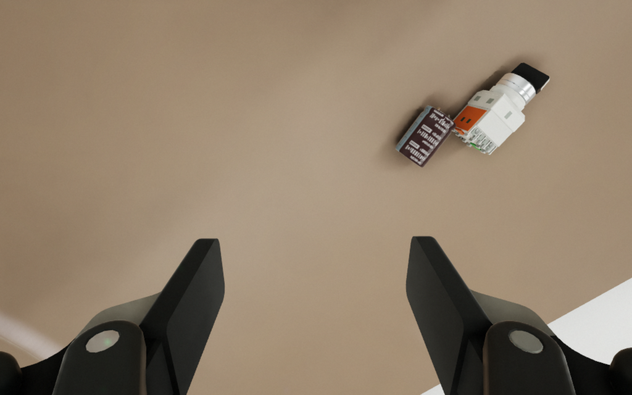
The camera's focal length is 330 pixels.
Q: I'm aiming for the small component at (423, 150): left or right from here?
A: Right
Q: Tool tip moves 40 cm along its heading. Still short of the white switch at (504, 109) afterwards? Return a boolean.
A: False
Q: What is the Euclidean distance from the gripper fingertips to the surface at (473, 230), in cm? Round it.
A: ~27 cm
Q: How far is it, along the gripper's heading, from the fingertips to the small component at (423, 150), in cm? Round it.
A: ~17 cm
Q: Which way to the white switch at (504, 109) from the tool tip, left or right?
A: Right
